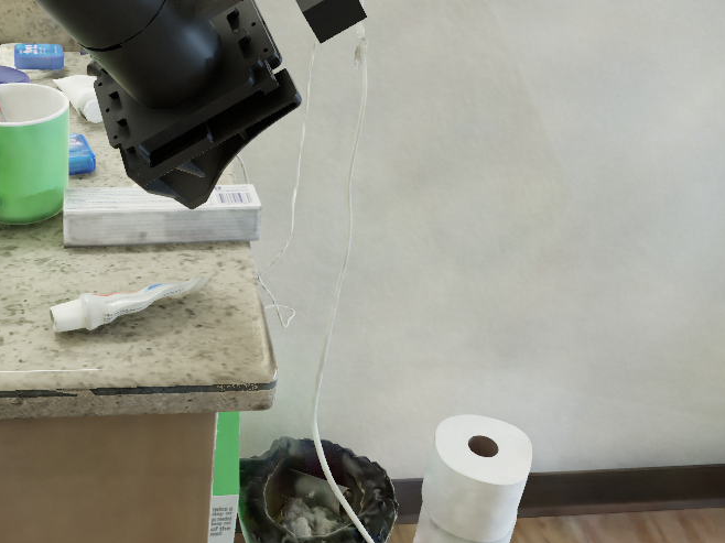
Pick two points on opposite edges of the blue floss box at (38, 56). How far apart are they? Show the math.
Physical size ≈ 5.1 cm
Edge pixels: (14, 56), (63, 56)
Size in pixels = 63 − 14 = 49 px
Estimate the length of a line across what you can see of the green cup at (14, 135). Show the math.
Physical size ≈ 11.0 cm
Edge pixels: (13, 224), (15, 82)
Size in pixels = √((15 − 13)² + (224 − 82)²) = 142 px
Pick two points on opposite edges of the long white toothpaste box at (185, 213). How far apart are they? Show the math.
Physical size ≈ 14.2 cm
Edge pixels: (62, 218), (261, 211)
Size in pixels = √((261 − 62)² + (218 − 211)²) = 199 px
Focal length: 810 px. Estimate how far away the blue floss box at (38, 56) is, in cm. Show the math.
Depth = focal length × physical size ÷ size in pixels = 810 × 5.1 ÷ 49 = 84.3 cm
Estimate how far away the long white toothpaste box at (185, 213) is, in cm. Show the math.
Depth = focal length × physical size ÷ size in pixels = 810 × 14.2 ÷ 199 = 57.8 cm
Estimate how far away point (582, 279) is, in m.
1.215
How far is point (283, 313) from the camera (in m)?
1.181
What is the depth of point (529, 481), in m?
1.419
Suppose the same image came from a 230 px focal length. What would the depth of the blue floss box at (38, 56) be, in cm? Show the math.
Depth = focal length × physical size ÷ size in pixels = 230 × 5.1 ÷ 49 = 23.9 cm
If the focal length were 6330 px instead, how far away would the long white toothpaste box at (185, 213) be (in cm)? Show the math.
Depth = focal length × physical size ÷ size in pixels = 6330 × 14.2 ÷ 199 = 451.7 cm
